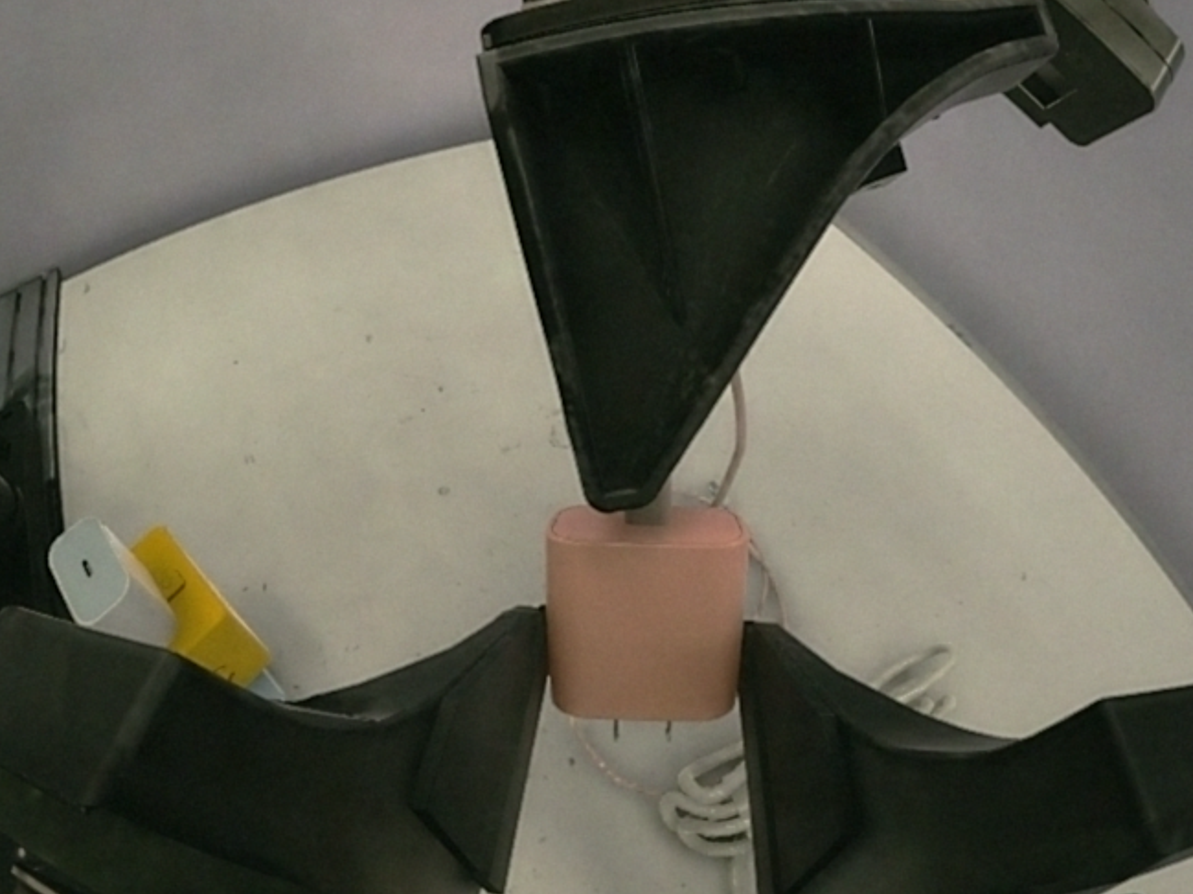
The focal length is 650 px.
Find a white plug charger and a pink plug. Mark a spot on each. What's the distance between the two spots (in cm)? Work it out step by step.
White plug charger: at (92, 567), depth ≈ 16.8 cm
Pink plug: at (651, 650), depth ≈ 12.9 cm
Offset in the image plane ≈ 19.4 cm
Depth offset = 16.8 − 12.9 = 3.9 cm
Distance = √(offset in the image plane² + depth offset²) = √(19.4² + 3.9²) = 19.8 cm
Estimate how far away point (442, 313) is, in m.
0.44
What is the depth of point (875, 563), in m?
0.38
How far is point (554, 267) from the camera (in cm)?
10.6
